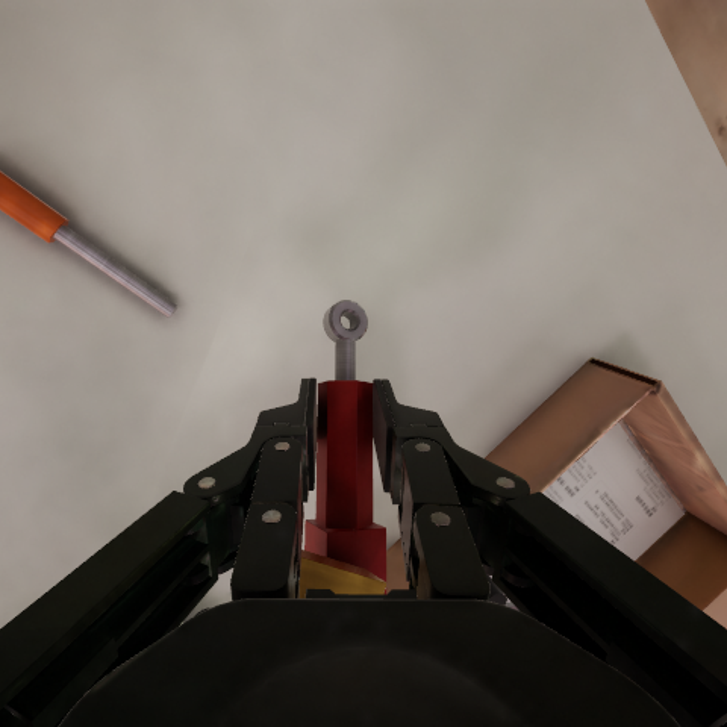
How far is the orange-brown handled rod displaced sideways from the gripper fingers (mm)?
Left: 126 mm

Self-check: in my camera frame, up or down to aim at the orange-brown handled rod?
Up

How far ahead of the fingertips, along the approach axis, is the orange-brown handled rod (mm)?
55 mm

